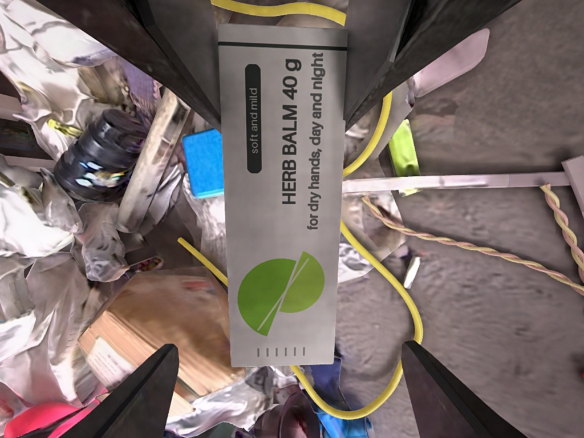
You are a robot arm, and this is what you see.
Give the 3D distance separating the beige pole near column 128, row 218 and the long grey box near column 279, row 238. Roughly 30.0 cm.
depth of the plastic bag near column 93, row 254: Roughly 25.0 cm.
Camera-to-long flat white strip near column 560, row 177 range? Roughly 17.9 cm.
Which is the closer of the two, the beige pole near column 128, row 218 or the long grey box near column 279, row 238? The long grey box.
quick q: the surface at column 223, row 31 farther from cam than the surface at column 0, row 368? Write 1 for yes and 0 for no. 0
